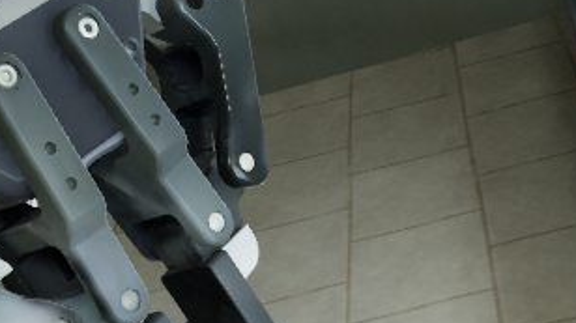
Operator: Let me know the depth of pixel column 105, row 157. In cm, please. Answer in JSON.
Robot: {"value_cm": 31.5}
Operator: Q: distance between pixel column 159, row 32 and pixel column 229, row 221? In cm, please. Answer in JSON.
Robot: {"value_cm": 5.4}
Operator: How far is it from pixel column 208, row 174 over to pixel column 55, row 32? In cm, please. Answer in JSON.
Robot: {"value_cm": 5.4}
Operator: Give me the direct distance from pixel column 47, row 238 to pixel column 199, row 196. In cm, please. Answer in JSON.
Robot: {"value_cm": 3.9}
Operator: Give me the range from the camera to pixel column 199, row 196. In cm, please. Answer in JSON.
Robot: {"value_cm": 30.6}
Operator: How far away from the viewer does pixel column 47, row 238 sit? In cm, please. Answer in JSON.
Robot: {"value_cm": 28.4}
